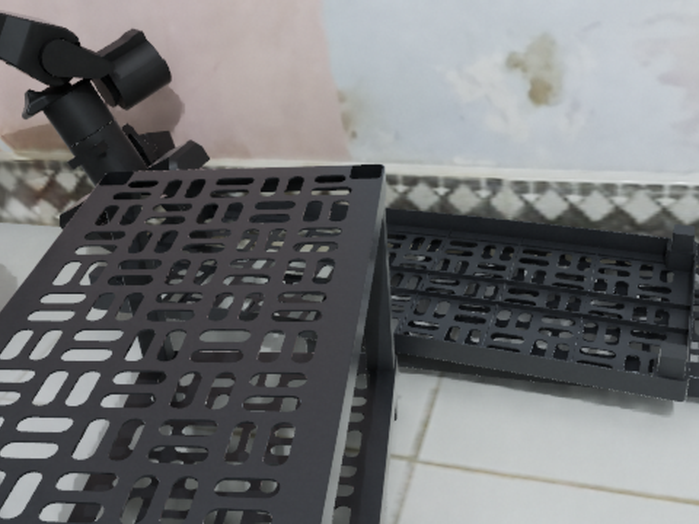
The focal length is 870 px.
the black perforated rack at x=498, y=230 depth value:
906 mm
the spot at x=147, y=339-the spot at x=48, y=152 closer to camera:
the spot at x=147, y=339
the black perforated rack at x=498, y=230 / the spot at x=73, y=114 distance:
447 mm
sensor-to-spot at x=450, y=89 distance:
891 mm
